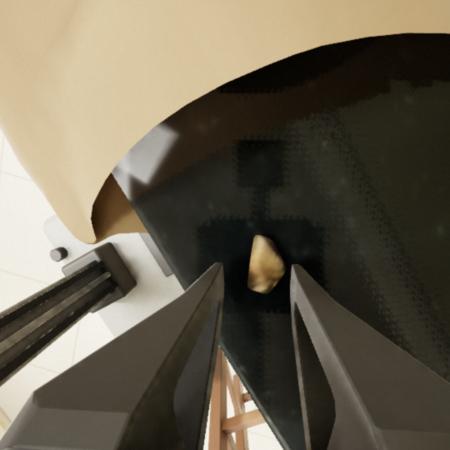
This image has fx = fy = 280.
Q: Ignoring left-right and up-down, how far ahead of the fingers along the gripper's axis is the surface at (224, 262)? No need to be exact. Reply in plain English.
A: Looks like 1 cm.
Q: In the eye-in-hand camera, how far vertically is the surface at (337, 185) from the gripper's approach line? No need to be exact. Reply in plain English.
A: Target offset 3 cm up.
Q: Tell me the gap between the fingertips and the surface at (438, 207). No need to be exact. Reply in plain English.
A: About 8 cm.
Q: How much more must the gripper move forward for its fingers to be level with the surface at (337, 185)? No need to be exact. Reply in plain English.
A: Roughly 2 cm.
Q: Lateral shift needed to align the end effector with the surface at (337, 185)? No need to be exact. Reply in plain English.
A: 3 cm to the right to line up with the surface at (337, 185).
